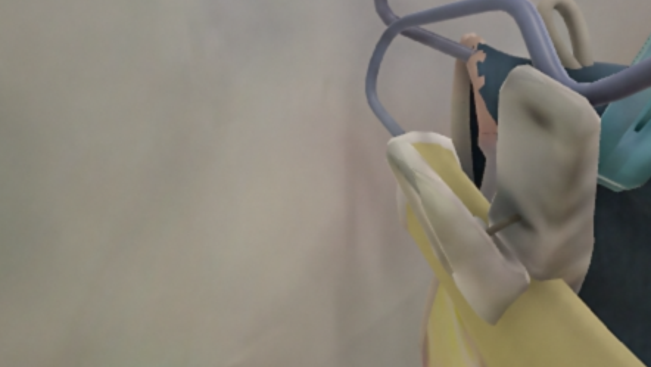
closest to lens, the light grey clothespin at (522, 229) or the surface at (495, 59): The light grey clothespin at (522, 229)
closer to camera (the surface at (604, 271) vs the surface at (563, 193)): The surface at (563, 193)
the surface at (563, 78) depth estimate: 0.066 meters
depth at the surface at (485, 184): 0.123 meters
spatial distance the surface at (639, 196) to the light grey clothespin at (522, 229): 0.050 meters
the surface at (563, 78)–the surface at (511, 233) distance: 0.027 meters
